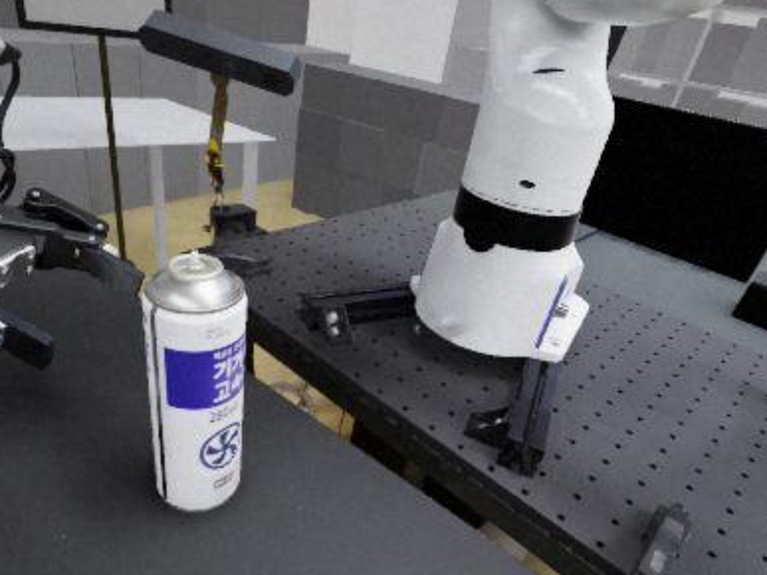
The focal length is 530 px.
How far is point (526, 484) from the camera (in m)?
0.41
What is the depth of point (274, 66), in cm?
53.8
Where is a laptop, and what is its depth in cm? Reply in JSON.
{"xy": [651, 179], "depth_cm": 91.5}
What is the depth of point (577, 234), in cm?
96.5
